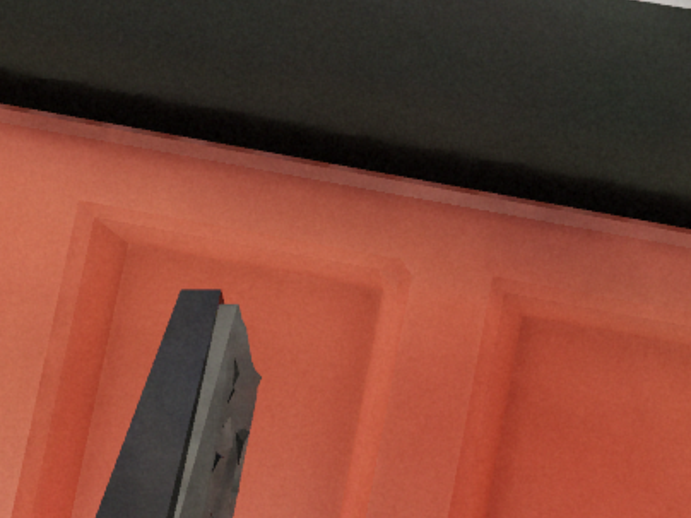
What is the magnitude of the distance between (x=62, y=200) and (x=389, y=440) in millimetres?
67

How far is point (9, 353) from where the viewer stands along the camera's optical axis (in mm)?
223

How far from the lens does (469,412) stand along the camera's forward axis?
21.1 cm

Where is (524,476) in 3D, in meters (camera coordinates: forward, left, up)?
(0.220, -0.031, -0.037)

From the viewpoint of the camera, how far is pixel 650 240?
0.208m

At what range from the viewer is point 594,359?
220 millimetres

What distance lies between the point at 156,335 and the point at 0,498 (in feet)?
0.118

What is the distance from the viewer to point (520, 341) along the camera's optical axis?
22.2 centimetres

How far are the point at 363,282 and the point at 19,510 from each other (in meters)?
0.067

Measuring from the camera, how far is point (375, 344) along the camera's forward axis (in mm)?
224

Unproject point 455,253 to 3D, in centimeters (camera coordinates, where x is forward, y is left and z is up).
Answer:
(21.3, -1.8, 0.1)

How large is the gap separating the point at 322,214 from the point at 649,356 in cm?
6.1

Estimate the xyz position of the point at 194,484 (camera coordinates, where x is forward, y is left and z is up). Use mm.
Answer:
(126, 14, -21)

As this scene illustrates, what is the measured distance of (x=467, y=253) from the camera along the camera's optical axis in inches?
8.36

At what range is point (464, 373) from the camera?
21.1 cm

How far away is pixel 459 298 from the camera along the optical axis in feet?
0.696
